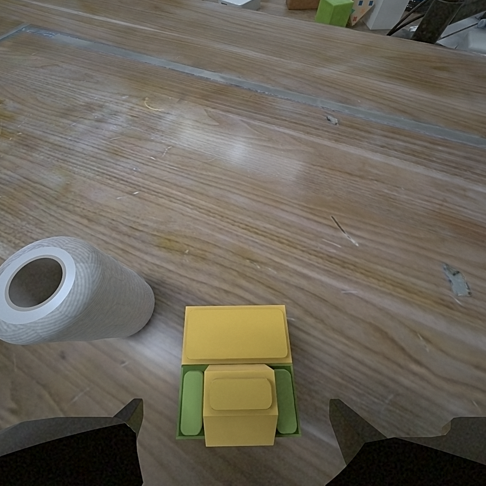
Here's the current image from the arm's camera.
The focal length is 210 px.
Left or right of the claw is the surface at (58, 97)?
Left.
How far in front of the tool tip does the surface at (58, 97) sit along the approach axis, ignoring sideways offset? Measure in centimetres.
23.2 cm.
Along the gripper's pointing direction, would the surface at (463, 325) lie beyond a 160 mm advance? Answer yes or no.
No.
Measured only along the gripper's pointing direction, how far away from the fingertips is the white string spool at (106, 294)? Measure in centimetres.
0.9 cm.
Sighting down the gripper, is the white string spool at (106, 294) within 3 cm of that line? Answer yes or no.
No.
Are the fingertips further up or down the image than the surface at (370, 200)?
Down.
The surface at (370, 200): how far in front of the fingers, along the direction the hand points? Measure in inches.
5.5 in.
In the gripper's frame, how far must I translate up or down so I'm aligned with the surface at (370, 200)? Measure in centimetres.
10.9 cm up.
